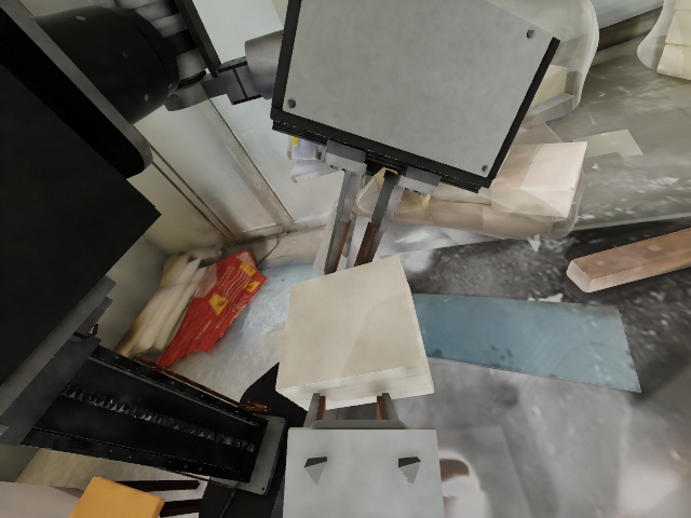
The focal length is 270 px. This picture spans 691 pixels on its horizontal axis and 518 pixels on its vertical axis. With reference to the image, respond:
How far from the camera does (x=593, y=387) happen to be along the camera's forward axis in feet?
0.674

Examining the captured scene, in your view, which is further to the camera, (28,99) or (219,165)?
(219,165)

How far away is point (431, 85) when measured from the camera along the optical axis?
148mm

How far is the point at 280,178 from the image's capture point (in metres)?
1.566

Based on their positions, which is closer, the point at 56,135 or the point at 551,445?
the point at 551,445

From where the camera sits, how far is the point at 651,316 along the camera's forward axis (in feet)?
0.726

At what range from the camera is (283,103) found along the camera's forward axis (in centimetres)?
14.2

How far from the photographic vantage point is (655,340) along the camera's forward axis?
210mm

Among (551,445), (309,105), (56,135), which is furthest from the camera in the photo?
(56,135)

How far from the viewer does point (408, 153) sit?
0.527 ft

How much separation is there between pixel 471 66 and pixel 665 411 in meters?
0.258

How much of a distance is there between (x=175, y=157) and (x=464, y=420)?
6.175 feet

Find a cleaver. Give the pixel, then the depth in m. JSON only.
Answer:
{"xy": [618, 261], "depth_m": 0.230}

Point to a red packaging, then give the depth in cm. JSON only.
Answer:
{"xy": [225, 299], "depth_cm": 180.4}

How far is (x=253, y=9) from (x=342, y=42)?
1251mm

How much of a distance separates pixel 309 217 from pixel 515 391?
162.4 centimetres

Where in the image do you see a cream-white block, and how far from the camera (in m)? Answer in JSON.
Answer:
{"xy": [559, 188], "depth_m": 0.266}

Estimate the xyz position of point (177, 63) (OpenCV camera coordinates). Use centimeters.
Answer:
(-25.6, -29.9, 41.4)

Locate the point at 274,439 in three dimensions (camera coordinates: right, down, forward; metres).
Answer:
(-0.195, 0.498, 0.746)

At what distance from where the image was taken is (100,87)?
0.294 m
